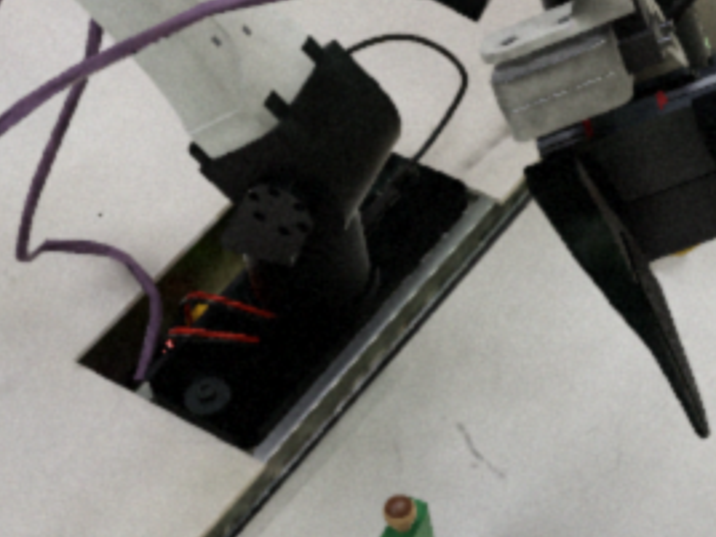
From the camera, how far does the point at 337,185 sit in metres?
0.93

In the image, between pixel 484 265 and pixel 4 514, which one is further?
pixel 484 265

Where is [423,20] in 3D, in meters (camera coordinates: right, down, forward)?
(0.039, -0.147, 1.186)

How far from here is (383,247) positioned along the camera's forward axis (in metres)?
1.06

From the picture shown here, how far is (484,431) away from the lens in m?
0.99

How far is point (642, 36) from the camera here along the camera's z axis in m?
0.67

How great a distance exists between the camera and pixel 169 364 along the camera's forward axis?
1032 millimetres

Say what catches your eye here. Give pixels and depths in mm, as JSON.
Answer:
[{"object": "toy person", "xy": [404, 514], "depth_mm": 871}]

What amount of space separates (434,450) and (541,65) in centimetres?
35.9

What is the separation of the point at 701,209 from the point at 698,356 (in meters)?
0.24

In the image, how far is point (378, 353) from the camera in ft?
3.47

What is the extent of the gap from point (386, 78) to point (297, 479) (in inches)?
10.84

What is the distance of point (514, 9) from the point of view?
1.18 meters

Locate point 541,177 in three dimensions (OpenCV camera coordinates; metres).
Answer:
(0.066, -0.033, 0.719)

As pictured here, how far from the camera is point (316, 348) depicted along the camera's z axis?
1.02 metres

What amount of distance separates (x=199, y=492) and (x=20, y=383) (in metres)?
0.13
